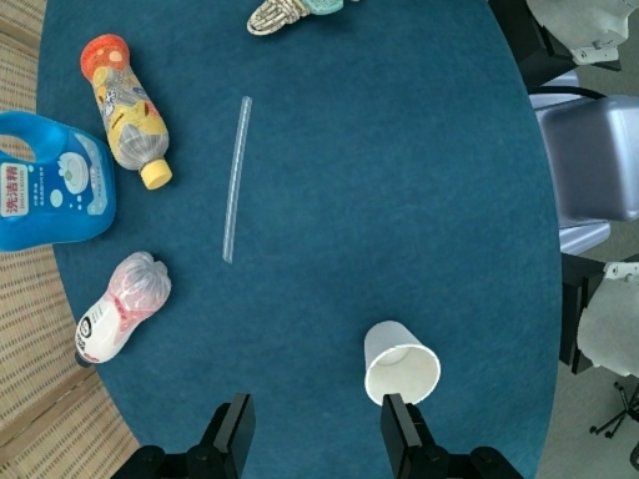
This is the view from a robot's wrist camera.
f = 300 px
<question>how far apart the white paper cup @ [399, 357] and the clear straw @ [227, 233]
Use centimeters.</question>
<answer>Approx. 24.4 centimetres</answer>
<question>how far apart the blue bottle @ [65, 157] and the orange drink bottle @ [119, 84]
Use centimeters.</question>
<answer>Approx. 9.9 centimetres</answer>
<question>how far apart the point at [95, 107] and the point at [585, 109]
Use centimeters.</question>
<answer>Approx. 75.2 centimetres</answer>
<question>how far apart the point at [527, 457] and the point at [396, 406]
Use centimeters.</question>
<answer>Approx. 56.1 centimetres</answer>
<question>how far apart the point at [137, 136] and the point at [15, 324]
Use centimeters.</question>
<answer>Approx. 64.7 centimetres</answer>
